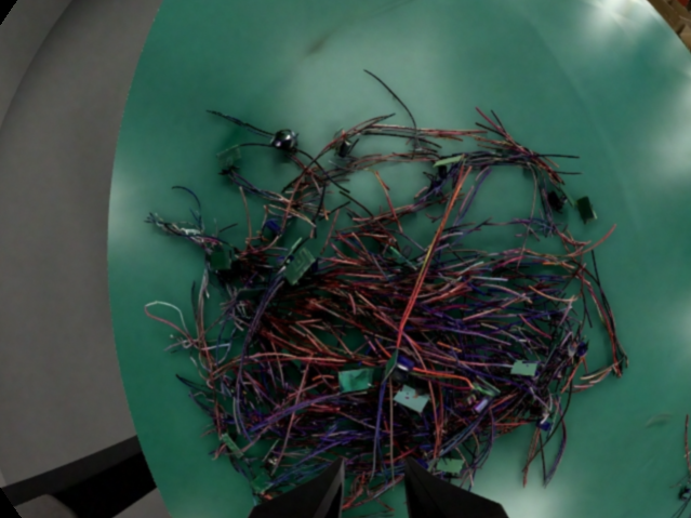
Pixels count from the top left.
> Estimate the vertical offset, in the gripper's own frame, from the end-effector axis to the surface at (512, 478). (in cm)
9.2 centimetres down
> what's the side-to-side gap from the fingers to the surface at (512, 478)
(in cm)
12.7 centimetres right
> What horizontal-and-vertical displacement aligns the gripper with the surface at (488, 463)? (in cm)
10.1 centimetres right and 7.0 centimetres down
